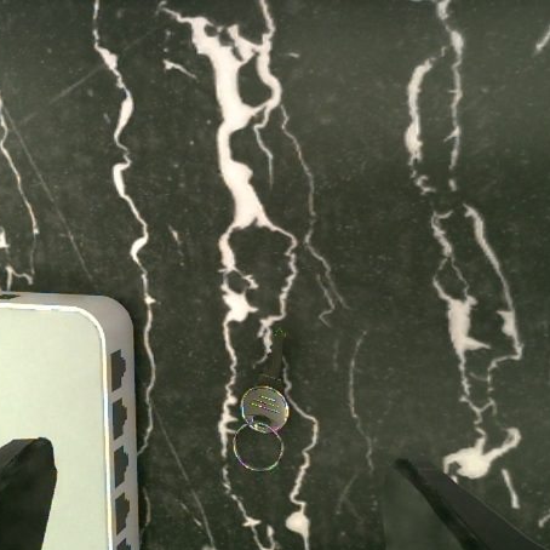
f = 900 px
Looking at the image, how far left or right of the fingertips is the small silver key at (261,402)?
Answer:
right by 1.1cm
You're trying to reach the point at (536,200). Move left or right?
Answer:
right
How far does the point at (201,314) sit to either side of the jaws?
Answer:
left by 0.9cm
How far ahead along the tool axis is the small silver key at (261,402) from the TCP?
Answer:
~8.3cm
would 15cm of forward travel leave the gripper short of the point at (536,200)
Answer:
no
